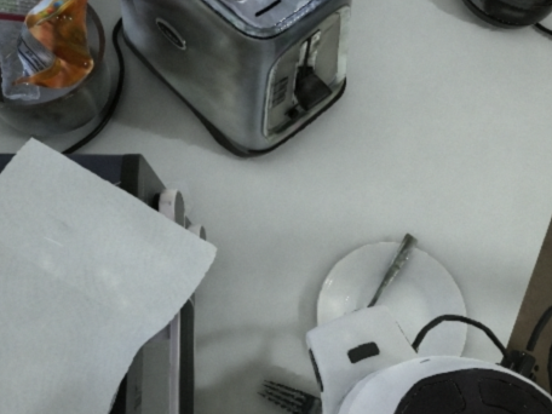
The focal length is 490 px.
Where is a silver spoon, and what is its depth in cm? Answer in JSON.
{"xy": [395, 264], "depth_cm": 56.0}
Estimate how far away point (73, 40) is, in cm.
47.8
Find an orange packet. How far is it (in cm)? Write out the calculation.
Location: (61, 59)
Opposite edges: (18, 38), (86, 38)
Size in pixels = 86 − 18 = 68 px
Physical size ≈ 6.8 cm
Depth = focal length × physical size ÷ size in pixels = 490 × 6.8 ÷ 68 = 49.0 cm
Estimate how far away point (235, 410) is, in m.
0.514
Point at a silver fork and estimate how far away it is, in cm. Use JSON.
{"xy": [311, 408], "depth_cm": 52.2}
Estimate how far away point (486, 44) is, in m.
0.692
